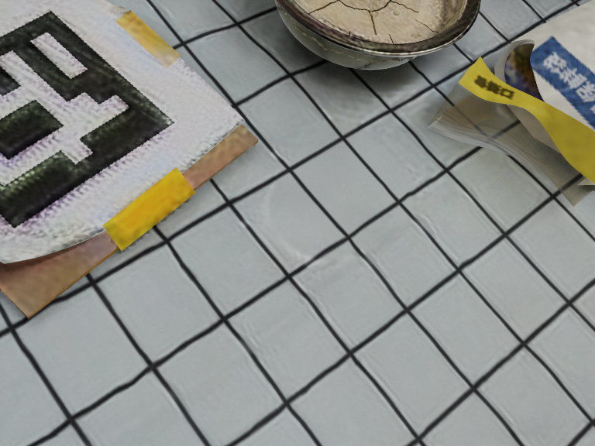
sensor-to-spot at (39,85) distance:
34.0 cm
the spot at (367,63) depth (from camera):
37.6 cm
measured depth of the spot at (368,2):
38.8 cm
the spot at (367,63) / the spot at (113,56) distance:
13.7 cm
the spot at (53,39) camera distance:
35.5 cm
the spot at (113,56) camera distance:
35.9 cm
3D distance between the spot at (368,2) and the spot at (39,85):
18.4 cm
